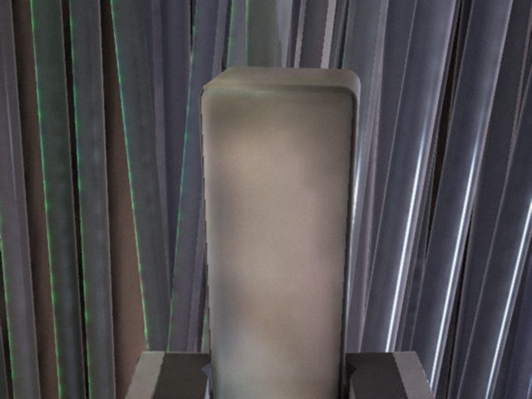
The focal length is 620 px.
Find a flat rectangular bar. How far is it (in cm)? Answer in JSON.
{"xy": [295, 303], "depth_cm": 11.4}
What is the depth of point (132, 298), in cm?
26.8
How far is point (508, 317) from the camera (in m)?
0.197
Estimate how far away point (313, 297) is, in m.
0.113
